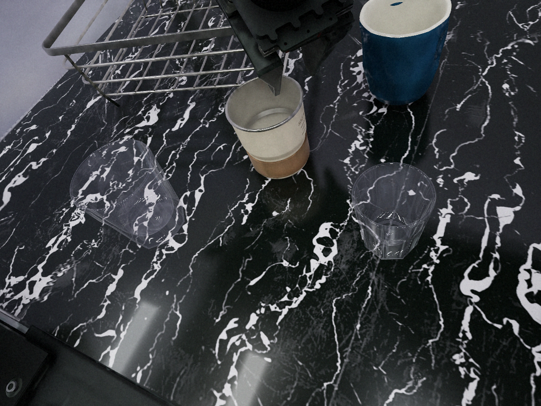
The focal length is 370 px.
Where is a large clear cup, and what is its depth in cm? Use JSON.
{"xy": [134, 181], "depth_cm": 40.4}
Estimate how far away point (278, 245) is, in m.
0.37
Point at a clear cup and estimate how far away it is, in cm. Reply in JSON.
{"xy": [395, 218], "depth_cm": 33.7}
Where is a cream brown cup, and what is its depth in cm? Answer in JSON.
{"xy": [248, 109], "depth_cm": 40.1}
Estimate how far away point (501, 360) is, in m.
0.27
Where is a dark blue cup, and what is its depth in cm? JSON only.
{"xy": [394, 76], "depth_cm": 38.0}
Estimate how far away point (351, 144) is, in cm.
41.6
